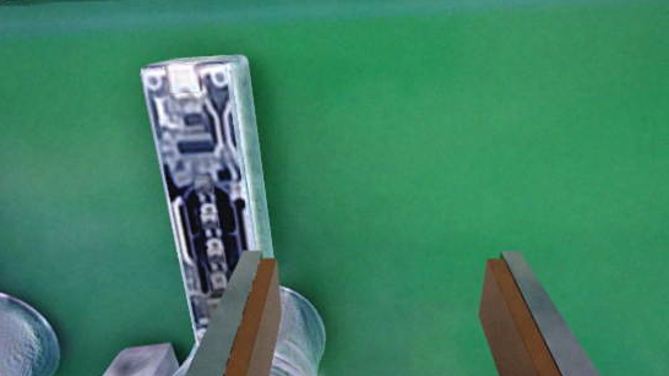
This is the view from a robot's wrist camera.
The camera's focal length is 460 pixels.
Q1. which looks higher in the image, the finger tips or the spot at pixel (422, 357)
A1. the finger tips

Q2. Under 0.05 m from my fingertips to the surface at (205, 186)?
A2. no

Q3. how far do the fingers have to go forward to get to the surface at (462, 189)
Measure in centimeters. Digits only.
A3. 8.1

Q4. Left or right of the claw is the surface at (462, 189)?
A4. right

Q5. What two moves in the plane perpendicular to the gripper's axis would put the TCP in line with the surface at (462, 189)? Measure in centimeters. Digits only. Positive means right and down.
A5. 3.6, 2.0

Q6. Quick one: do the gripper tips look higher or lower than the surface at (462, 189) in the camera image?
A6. lower

